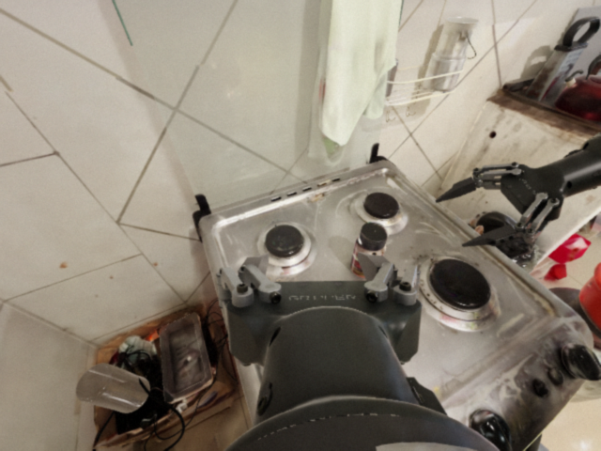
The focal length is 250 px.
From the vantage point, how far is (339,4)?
1.375 feet

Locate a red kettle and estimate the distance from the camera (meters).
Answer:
(585, 90), 0.769 meters

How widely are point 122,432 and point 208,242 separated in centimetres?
81.8

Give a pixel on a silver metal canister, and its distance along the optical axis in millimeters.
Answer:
(445, 53), 638 millimeters

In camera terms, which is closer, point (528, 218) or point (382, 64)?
point (528, 218)

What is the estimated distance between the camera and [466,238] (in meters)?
0.512

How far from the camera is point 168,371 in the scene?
0.870 meters

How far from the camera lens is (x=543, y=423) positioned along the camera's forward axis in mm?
327

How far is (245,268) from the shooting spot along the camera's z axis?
151 millimetres

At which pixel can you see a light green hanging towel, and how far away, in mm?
(362, 82), 520 mm

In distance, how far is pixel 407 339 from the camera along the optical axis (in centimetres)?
10.9

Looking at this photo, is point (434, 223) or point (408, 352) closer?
point (408, 352)

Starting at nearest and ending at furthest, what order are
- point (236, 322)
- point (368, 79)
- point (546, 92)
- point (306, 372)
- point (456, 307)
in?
1. point (306, 372)
2. point (236, 322)
3. point (456, 307)
4. point (368, 79)
5. point (546, 92)

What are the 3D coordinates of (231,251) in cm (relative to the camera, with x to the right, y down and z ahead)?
(-13.7, 5.1, 49.7)

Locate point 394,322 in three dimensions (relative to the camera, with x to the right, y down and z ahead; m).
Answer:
(0.040, 0.041, 0.106)

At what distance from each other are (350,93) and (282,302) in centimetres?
51.6

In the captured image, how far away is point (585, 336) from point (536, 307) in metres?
0.067

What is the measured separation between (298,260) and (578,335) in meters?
0.447

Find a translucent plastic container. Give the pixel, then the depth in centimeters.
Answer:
[189, 372], 88.6 centimeters

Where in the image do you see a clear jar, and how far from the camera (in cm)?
(120, 390), 73.8 cm

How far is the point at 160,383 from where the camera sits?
0.939m

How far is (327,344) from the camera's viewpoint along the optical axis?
7.1 centimetres

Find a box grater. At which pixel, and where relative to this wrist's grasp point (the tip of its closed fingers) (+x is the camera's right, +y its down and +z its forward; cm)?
(550, 78), offset (83.1, -52.0, 60.5)
